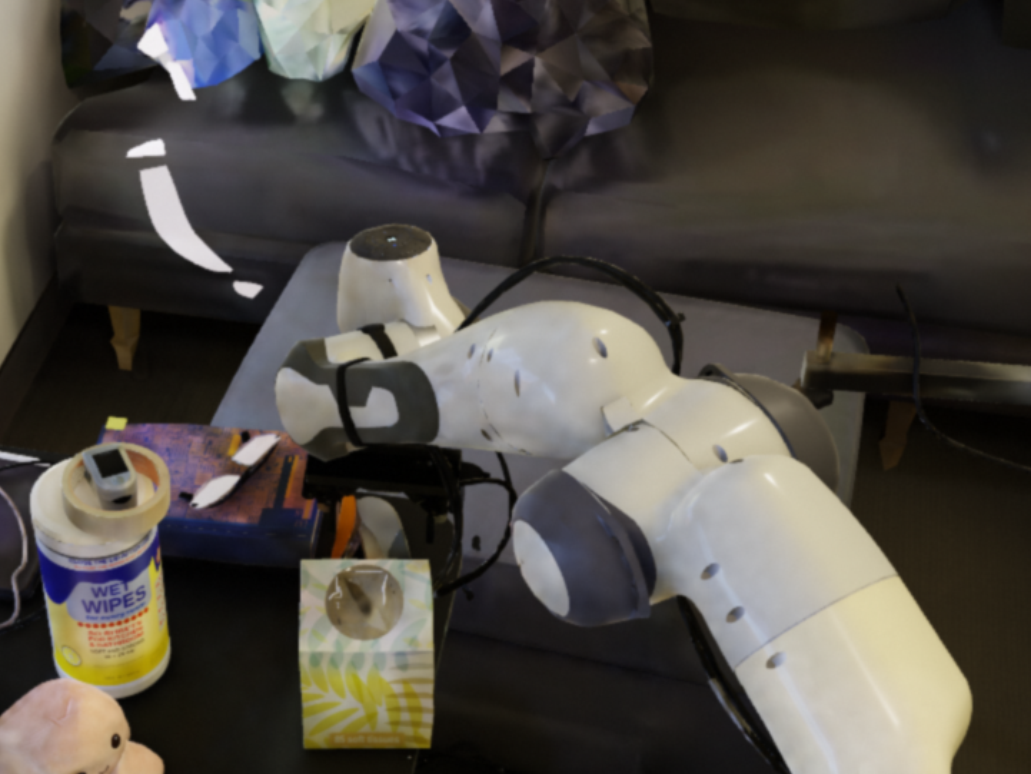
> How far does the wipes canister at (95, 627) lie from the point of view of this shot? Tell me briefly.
Depth: 1.70 m.
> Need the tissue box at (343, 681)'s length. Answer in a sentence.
I'd say 0.17 m.
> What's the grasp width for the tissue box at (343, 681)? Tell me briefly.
Just about 0.11 m.
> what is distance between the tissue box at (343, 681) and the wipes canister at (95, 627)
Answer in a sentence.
My estimate is 0.23 m.
